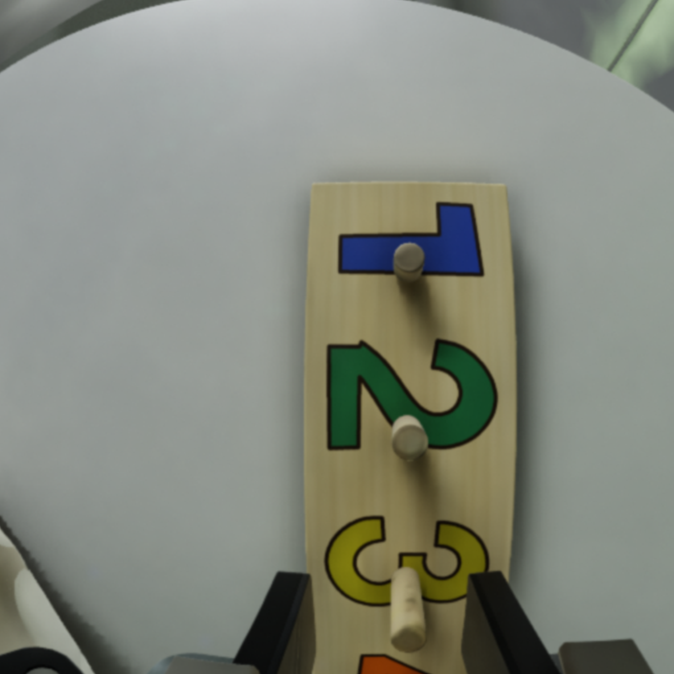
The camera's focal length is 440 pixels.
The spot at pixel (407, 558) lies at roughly 10.3 centimeters from the camera.
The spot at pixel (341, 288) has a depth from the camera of 11.1 centimeters.
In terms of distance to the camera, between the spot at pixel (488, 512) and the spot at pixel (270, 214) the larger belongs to the spot at pixel (270, 214).
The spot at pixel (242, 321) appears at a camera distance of 12.8 centimeters.
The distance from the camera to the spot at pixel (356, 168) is 12.8 centimeters.
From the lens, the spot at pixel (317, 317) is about 11.1 centimeters away.
